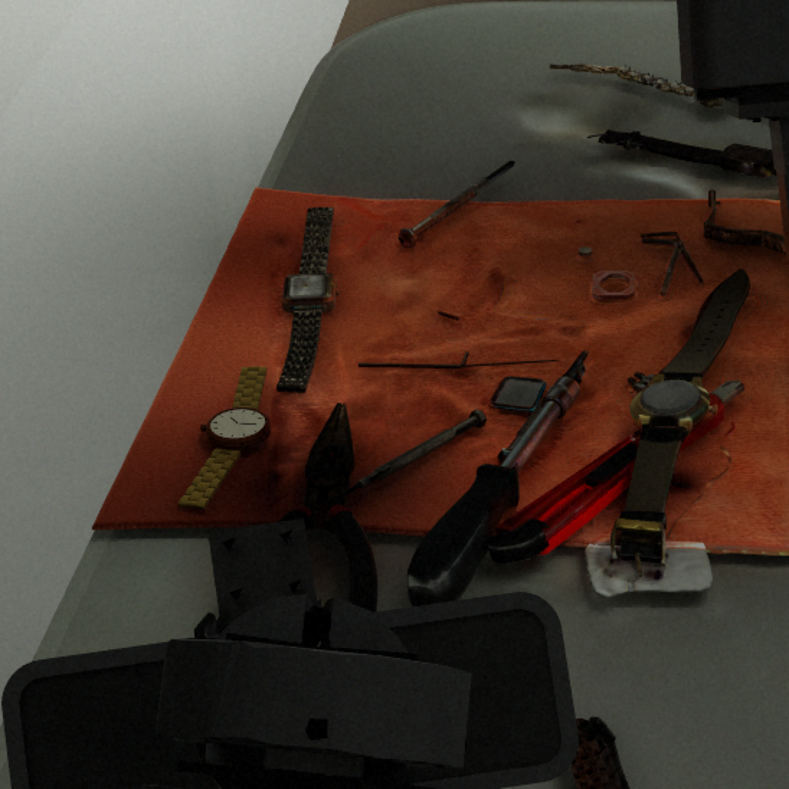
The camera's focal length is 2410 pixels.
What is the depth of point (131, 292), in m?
2.723
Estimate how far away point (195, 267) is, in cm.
276.7
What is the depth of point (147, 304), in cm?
269.8
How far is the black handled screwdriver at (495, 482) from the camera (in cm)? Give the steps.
Real span ≈ 2.0 cm
Endpoints: (476, 469), (519, 498)
Span in pixels = √((519 − 476)² + (498 − 469)²) = 52 px
Distance = focal length × real span ÷ span in pixels = 2410 × 2.0 ÷ 52 = 92.7 cm
